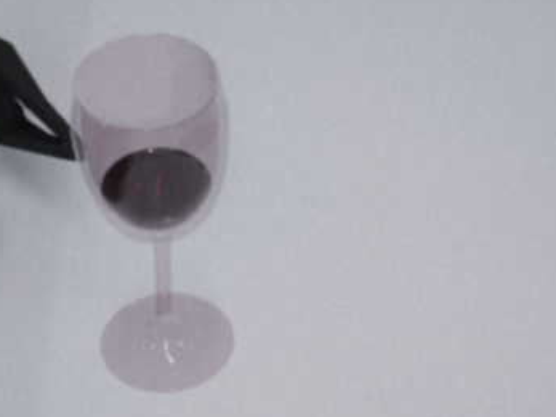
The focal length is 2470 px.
> Is the surface at (50, 45) further away from the camera than the wine glass at (146, 106)? Return JSON.
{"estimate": true}
> Give the depth of the surface at (249, 164) relative to the camera. Give it in cm. Return JSON.
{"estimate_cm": 146}
> The surface at (324, 297) is how far from the camera? Give it in cm. Return JSON.
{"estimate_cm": 138}
> i need the depth for the surface at (542, 380)
Give it in cm. Return JSON.
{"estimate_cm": 133}
